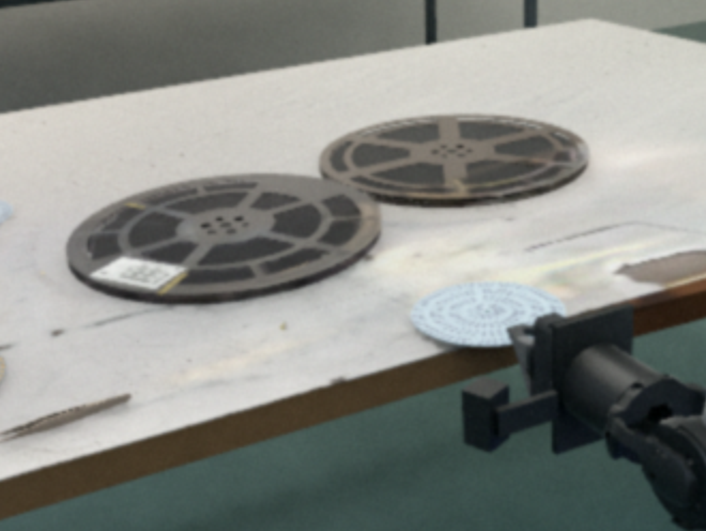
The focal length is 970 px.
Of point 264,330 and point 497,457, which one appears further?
point 497,457

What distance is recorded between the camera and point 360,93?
5.022ft

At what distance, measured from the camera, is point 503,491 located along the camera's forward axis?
73.94 inches

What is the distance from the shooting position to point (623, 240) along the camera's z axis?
0.950 m

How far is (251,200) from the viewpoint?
42.55 inches

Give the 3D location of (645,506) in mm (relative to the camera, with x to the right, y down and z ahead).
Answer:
(541, 445, 1816)

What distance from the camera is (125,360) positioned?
0.789 metres

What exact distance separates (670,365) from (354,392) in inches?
66.39

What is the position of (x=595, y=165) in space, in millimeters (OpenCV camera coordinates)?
(287, -118, 1153)

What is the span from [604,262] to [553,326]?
0.258 metres

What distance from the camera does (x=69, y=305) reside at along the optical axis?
89.0 cm

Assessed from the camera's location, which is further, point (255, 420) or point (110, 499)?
point (110, 499)

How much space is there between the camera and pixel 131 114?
4.910 ft

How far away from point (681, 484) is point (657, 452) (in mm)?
25

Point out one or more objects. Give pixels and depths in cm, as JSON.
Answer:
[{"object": "black chip reel", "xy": [212, 253], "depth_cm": 95.6}, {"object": "tweezers", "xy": [78, 412], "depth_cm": 70.9}]

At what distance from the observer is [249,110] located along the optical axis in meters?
1.477

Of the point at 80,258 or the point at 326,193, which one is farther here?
the point at 326,193

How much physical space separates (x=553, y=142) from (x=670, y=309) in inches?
16.22
